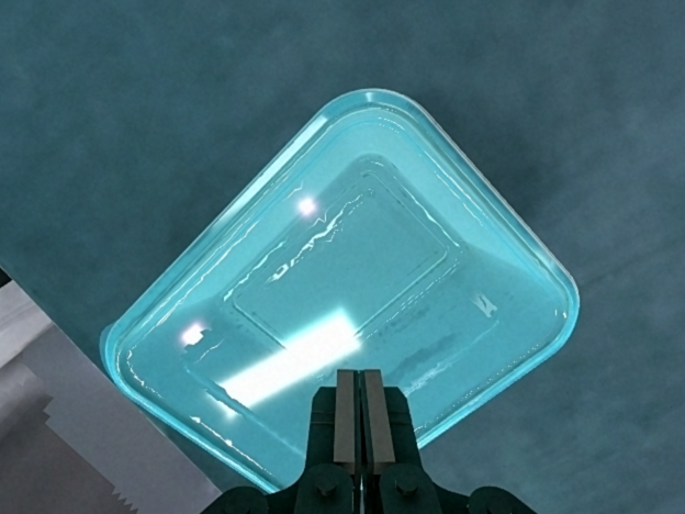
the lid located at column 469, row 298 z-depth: 14.8 centimetres.
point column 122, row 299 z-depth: 20.8 centimetres.
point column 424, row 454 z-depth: 25.1 centimetres.
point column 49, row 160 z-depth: 18.1 centimetres.
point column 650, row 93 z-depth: 17.5 centimetres.
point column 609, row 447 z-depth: 25.1 centimetres.
